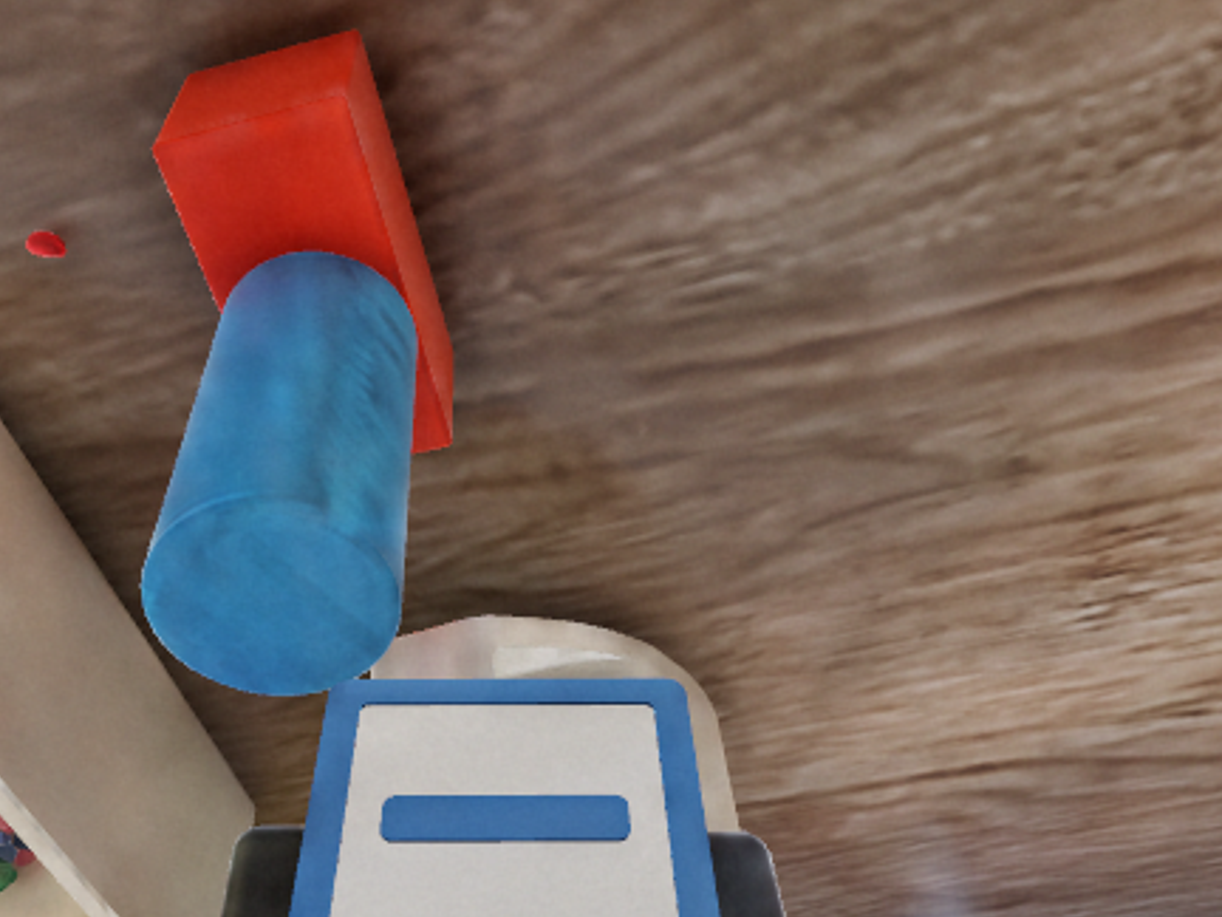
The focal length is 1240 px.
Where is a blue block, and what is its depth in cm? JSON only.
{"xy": [312, 335], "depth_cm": 15.8}
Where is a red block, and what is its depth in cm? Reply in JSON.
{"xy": [315, 188], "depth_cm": 17.0}
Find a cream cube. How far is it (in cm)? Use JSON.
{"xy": [510, 881], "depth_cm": 8.7}
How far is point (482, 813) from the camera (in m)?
0.09
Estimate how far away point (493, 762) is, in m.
0.10
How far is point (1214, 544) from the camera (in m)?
0.25
